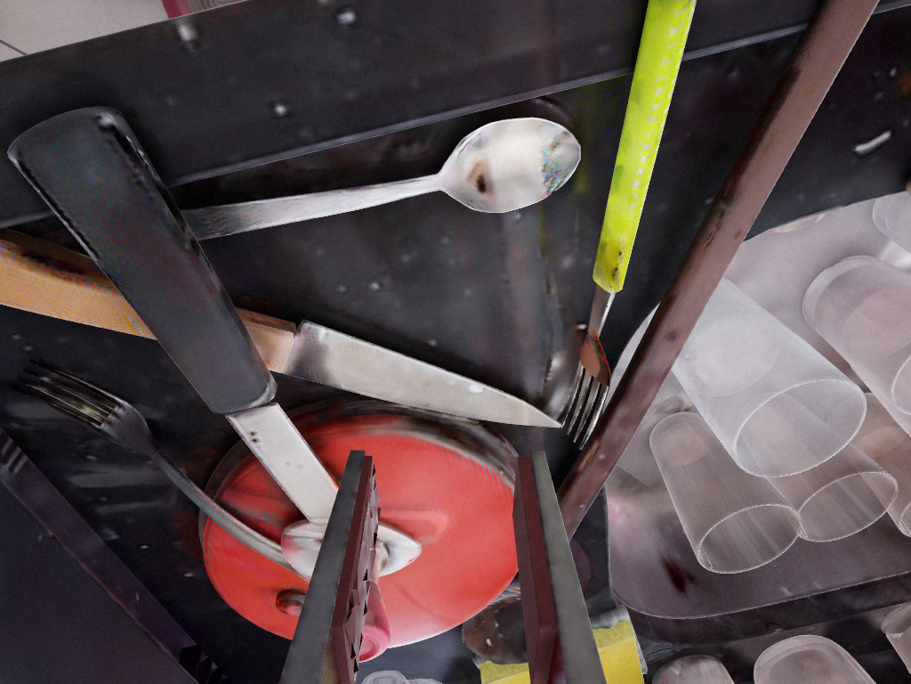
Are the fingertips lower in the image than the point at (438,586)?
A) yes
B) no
B
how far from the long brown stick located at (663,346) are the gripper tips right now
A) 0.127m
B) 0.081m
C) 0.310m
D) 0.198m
A
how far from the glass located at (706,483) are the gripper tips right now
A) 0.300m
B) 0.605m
A
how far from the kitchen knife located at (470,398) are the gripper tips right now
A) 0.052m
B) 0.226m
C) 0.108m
C
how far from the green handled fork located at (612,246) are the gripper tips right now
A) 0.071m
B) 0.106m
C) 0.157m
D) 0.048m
B
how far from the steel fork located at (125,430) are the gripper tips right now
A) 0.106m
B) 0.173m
B
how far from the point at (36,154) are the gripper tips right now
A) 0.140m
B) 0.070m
A
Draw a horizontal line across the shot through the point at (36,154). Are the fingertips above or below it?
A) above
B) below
B
